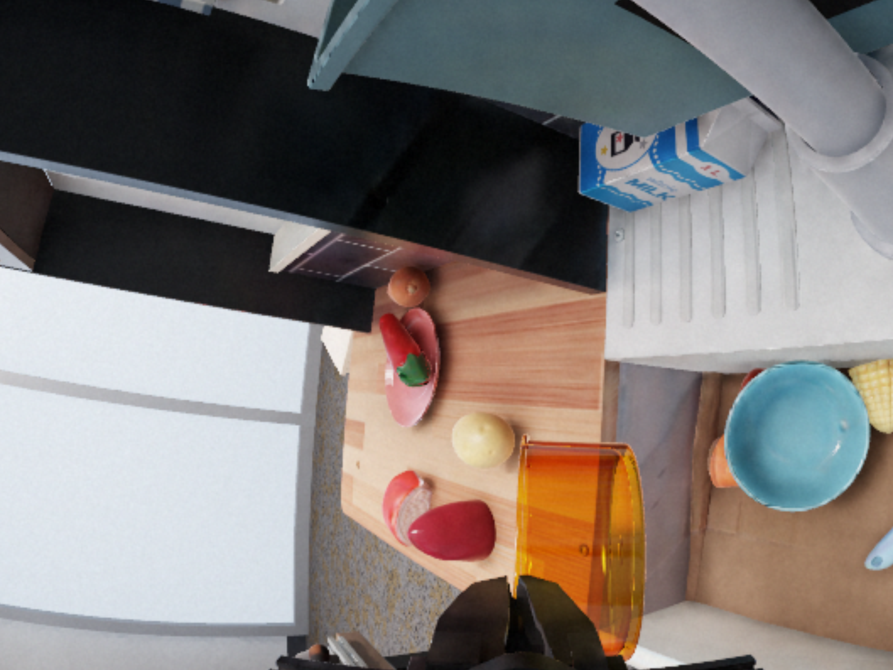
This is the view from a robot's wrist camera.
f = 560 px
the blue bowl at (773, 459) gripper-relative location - Right by 133 mm, up by 13 mm, forward by 128 mm
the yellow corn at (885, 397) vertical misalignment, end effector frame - Up by 45 mm
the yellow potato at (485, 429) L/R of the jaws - Left
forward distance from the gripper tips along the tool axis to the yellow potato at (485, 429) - 183 mm
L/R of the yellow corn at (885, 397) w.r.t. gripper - Right
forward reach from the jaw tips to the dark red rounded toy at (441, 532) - 193 mm
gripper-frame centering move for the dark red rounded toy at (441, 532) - Left by 44 mm, down by 40 mm
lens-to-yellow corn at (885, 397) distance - 214 mm
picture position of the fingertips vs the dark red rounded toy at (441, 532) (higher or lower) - Lower
